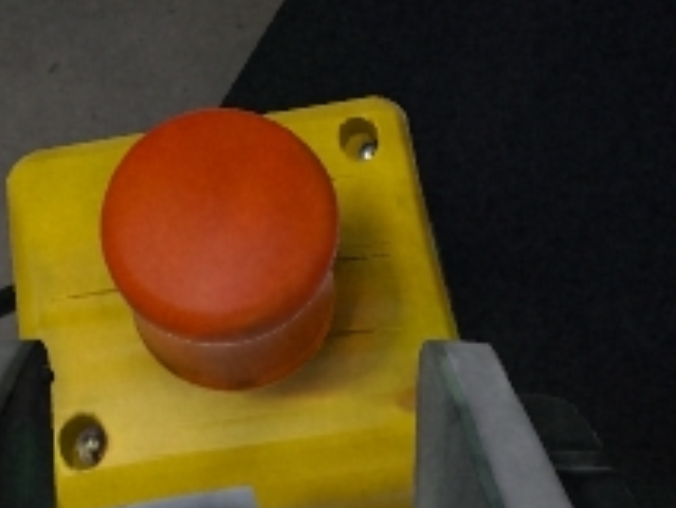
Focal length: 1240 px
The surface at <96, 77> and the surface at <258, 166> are 104.0 cm apart.
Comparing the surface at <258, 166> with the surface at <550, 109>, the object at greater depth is the surface at <550, 109>.
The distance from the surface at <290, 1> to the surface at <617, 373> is 12.2 cm.
